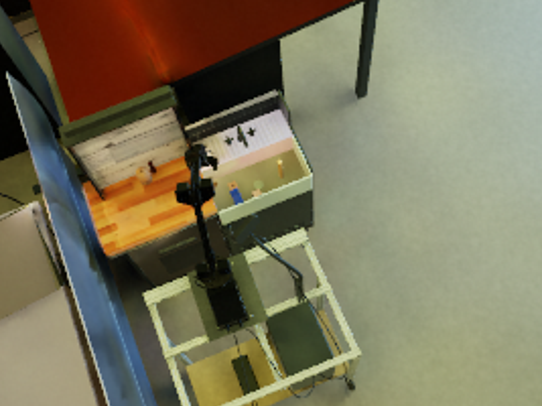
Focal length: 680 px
Query: Is pixel <520, 106> or is the flat rectangular panel at pixel <3, 248> the farther one from the camera? Reply in plain English.
Result: Of the pair pixel <520, 106> and the flat rectangular panel at pixel <3, 248>, the one farther out is pixel <520, 106>.
Query: What's the depth of pixel <417, 163> in this frame? In meters, please. Reply in plain English.
Result: Relative to the camera, pixel <417, 163> sits at a depth of 2.85 m.
Query: Please report the distance between the lens and pixel <431, 305>. In meters, please. Reply in plain English.
Result: The camera's distance to pixel <431, 305> comes out to 2.62 m.
Query: Pixel <488, 110> is how far from the camera? In meters, please. Reply in plain English.
Result: The camera is separated from pixel <488, 110> by 2.93 m.
Query: What depth would a depth sensor at the camera report for pixel <27, 287>? In meters, please. Reply in plain English.
Result: Relative to the camera, pixel <27, 287> sits at a depth of 1.99 m.
Query: Depth estimate for pixel <368, 293>, please. In meters, please. Reply in plain English.
Result: The photo places pixel <368, 293> at a depth of 2.65 m.
Query: Can you tell how far pixel <279, 177> is from the camera? In meters, please. Reply in plain English.
Result: The camera sees pixel <279, 177> at a depth of 2.37 m.
